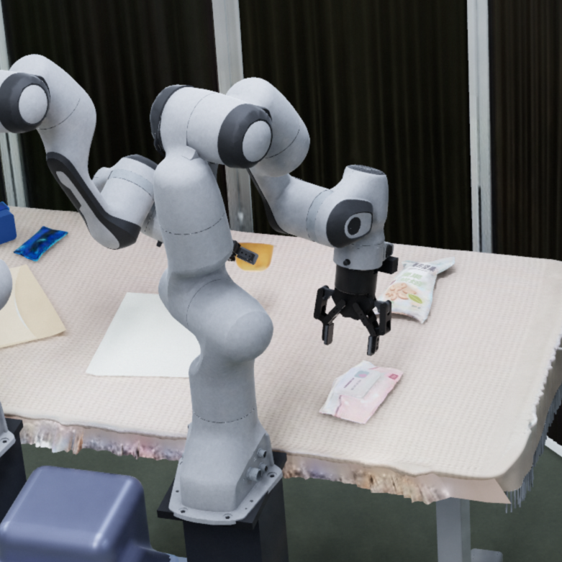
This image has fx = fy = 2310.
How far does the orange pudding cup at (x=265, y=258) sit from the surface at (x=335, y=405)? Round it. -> 0.4 m
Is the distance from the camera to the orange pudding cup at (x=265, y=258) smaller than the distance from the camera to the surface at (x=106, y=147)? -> Yep
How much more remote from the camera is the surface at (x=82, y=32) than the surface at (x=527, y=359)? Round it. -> 0.8 m
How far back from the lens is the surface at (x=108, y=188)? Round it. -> 4.3 m
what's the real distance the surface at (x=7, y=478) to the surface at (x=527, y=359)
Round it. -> 1.0 m
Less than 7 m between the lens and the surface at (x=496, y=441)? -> Yep
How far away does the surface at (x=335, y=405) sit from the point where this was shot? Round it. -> 4.2 m
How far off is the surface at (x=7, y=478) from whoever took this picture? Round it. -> 4.2 m
